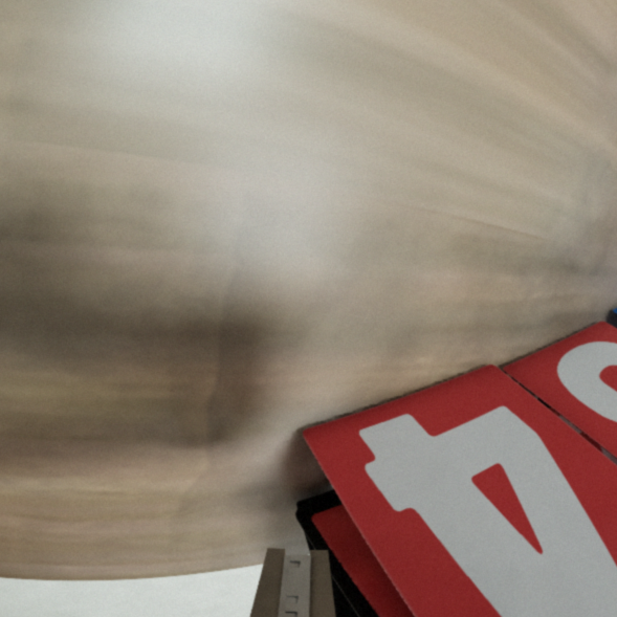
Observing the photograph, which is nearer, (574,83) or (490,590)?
(490,590)

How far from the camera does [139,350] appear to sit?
0.100 meters

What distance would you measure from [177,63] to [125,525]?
0.473ft

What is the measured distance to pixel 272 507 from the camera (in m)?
0.157

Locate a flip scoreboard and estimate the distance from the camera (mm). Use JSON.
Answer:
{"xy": [581, 596], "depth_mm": 75}

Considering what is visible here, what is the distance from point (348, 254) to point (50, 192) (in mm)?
72

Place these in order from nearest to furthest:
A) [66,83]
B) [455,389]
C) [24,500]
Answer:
[66,83] < [24,500] < [455,389]

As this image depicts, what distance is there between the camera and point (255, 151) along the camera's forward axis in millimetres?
87

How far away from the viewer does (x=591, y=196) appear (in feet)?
0.460

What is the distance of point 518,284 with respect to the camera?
145 millimetres

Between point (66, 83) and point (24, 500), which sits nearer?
point (66, 83)

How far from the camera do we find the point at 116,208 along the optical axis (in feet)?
0.267

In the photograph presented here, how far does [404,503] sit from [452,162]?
0.305 ft

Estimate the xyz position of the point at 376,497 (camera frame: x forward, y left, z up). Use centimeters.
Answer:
(11.1, -1.8, -5.2)

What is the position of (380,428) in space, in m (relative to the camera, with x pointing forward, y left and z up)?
(0.134, -0.023, -0.039)

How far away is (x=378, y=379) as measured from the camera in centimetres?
14.0

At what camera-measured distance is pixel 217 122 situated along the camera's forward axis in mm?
80
